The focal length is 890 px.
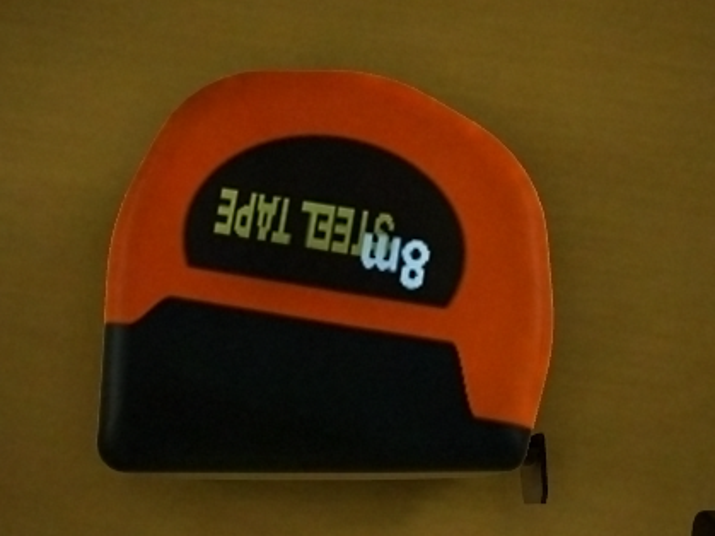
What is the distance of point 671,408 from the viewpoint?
0.643 ft

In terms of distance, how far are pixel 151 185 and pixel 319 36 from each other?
77mm

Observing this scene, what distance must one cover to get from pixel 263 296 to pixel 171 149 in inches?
1.28

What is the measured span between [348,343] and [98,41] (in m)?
0.11

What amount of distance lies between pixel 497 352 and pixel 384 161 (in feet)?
0.13

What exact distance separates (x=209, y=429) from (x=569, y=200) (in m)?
0.10

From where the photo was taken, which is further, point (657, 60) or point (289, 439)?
point (657, 60)

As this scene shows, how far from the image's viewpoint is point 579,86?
0.708 feet

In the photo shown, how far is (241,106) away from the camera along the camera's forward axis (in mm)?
165

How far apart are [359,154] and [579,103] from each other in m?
0.08

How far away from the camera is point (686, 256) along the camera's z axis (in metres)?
0.20

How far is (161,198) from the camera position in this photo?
160mm

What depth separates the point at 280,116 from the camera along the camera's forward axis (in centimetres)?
16.4

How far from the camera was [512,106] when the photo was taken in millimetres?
214

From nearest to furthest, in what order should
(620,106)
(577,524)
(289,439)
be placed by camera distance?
(289,439)
(577,524)
(620,106)

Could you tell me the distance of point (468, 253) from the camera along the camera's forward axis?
6.21 inches

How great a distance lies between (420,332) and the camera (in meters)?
0.15

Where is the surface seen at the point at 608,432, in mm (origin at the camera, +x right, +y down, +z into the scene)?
(55, 36, 195)

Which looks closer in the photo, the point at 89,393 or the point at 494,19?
the point at 89,393

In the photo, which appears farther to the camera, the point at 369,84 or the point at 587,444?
the point at 587,444

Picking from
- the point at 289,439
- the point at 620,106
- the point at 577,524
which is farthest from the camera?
the point at 620,106

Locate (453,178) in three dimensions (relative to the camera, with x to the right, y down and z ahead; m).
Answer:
(0.017, -0.016, 0.161)

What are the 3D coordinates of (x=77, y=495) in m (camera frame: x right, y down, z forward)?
(-0.060, 0.049, 0.191)
